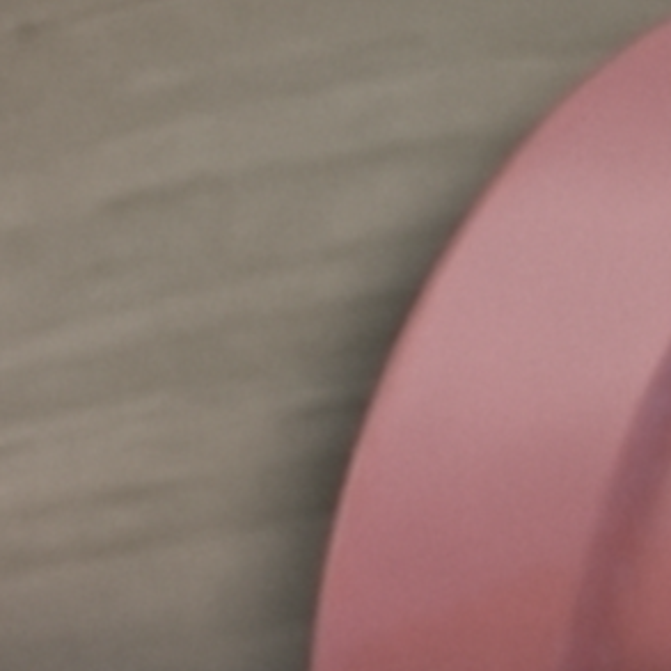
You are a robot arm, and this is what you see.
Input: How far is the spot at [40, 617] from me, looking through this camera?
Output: 11.3 cm
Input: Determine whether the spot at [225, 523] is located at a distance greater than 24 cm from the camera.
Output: no
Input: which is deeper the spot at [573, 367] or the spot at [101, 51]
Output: the spot at [101, 51]
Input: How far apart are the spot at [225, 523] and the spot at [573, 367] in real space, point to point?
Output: 6.7 cm
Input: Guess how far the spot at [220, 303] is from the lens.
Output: 11.8 cm
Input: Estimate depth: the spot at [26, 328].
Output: 11.9 cm
